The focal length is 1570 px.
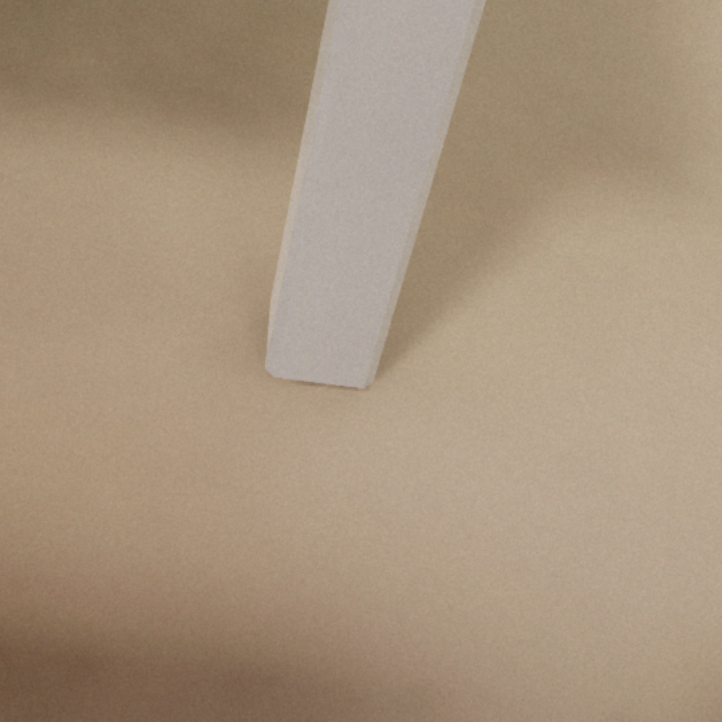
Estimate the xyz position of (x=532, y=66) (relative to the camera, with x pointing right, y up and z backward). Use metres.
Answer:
(0.094, 0.163, -0.877)

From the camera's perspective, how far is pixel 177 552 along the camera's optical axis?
25.65 inches

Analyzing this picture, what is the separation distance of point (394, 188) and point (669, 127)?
11.77 inches

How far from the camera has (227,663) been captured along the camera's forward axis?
2.050 feet

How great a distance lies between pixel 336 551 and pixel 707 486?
0.18m

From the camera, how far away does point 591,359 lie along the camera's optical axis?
0.75 m

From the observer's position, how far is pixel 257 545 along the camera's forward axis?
0.66 meters

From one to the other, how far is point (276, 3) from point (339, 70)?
12.75 inches

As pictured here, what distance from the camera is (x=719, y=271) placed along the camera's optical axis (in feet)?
2.64

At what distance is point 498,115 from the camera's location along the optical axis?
2.783 feet

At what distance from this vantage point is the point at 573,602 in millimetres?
671

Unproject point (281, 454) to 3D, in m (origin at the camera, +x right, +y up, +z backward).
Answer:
(-0.035, -0.041, -0.691)

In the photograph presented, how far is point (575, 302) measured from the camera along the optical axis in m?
0.78

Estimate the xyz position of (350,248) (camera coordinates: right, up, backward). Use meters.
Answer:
(-0.005, 0.046, -0.643)

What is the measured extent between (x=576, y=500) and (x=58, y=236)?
0.27 m

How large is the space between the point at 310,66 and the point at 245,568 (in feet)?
1.03

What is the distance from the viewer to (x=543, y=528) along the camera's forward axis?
2.267 ft
